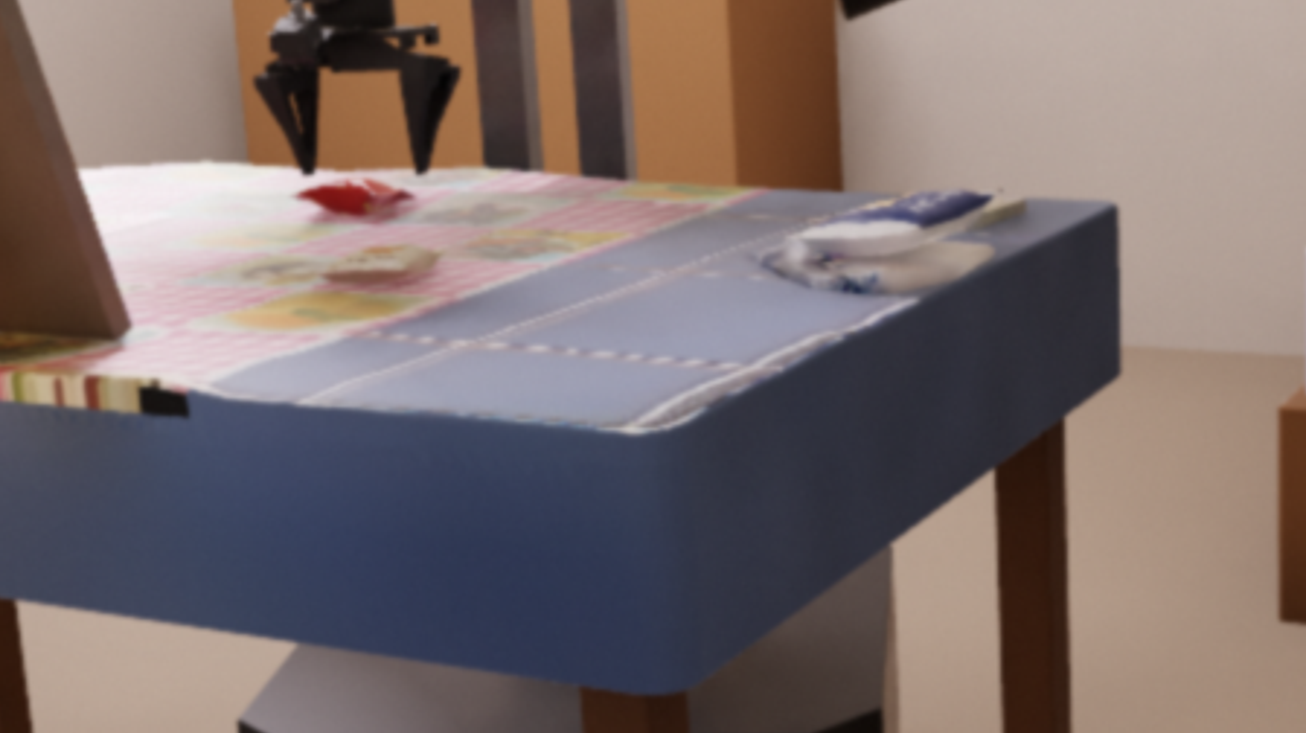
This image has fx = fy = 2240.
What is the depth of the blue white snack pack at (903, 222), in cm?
155.0
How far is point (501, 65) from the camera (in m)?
2.153
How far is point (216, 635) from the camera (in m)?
3.103
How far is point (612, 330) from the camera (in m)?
1.372
